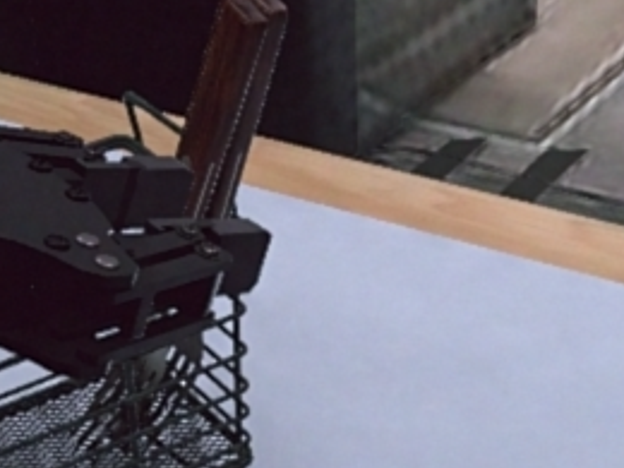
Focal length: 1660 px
camera depth of the wooden handled utensil at (219, 85)	51.0 cm
camera depth of the spot at pixel (313, 442)	66.2 cm
camera depth of the spot at pixel (150, 255)	37.7 cm
camera depth of the spot at pixel (442, 404)	68.2 cm
